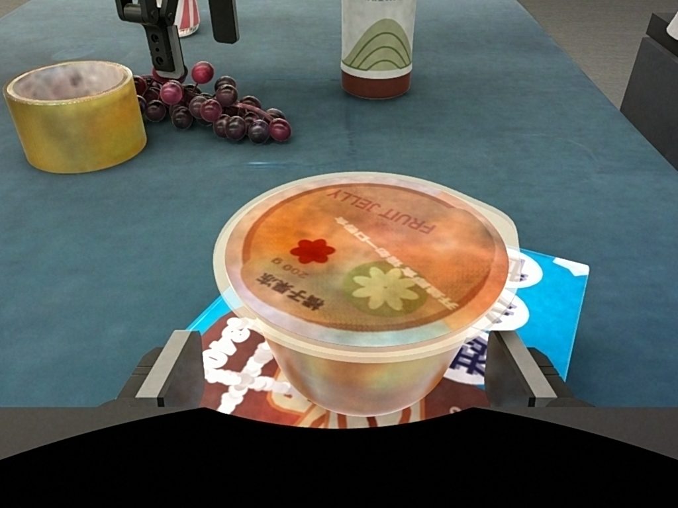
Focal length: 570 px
(1) Tell me if point (243, 356) is farther away than the brown container seen at (383, 72). Answer yes or no.
Solution: No
(2) Quick one: depth of the yellow tape roll seen at (108, 131)?
Solution: 16.4 inches
(3) Camera-to-orange jelly cup seen at (394, 312) range?
Solution: 5.9 inches
(4) Please report the distance between the lens and the dark red grapes seen at (151, 96).
Solution: 19.7 inches
(5) In the actual world, the orange jelly cup seen at (394, 312) is how far from the dark red grapes seen at (151, 96)?
Solution: 16.6 inches
